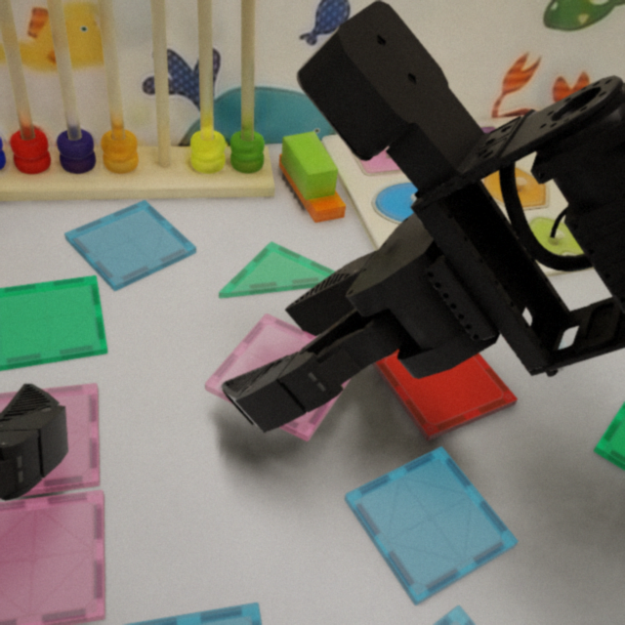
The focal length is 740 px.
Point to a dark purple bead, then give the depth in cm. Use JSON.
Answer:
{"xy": [74, 167], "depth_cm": 62.4}

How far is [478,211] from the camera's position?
338mm

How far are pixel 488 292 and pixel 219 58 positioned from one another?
1.357 feet

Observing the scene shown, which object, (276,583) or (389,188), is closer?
(276,583)

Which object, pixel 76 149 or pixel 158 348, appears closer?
pixel 158 348

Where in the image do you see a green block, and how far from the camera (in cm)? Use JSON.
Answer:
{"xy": [311, 177], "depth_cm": 61.5}

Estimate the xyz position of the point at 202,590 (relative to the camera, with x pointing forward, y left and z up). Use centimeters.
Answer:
(40.5, 6.0, -15.2)

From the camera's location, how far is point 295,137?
25.51 inches

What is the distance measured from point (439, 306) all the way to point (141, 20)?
402 mm

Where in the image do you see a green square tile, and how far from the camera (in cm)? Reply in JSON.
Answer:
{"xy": [66, 314], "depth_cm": 52.8}

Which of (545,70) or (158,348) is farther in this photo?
(545,70)

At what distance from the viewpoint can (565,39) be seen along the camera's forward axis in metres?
0.719

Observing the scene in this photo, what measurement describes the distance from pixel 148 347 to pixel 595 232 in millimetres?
334

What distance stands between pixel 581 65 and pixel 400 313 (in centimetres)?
52.3

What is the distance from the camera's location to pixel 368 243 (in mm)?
619

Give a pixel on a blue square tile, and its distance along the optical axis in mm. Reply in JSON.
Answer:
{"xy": [408, 520], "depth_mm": 439}

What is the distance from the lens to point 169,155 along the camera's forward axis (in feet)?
2.111

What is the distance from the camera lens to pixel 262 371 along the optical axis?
1.356 ft

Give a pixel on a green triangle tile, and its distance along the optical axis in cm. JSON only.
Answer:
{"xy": [258, 278], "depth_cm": 57.1}

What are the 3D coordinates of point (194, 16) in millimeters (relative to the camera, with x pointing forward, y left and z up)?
(606, 96, 242)

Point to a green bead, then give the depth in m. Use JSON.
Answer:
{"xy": [255, 151], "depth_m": 0.636}

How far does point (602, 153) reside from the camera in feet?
0.857

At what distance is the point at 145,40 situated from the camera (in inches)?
24.09
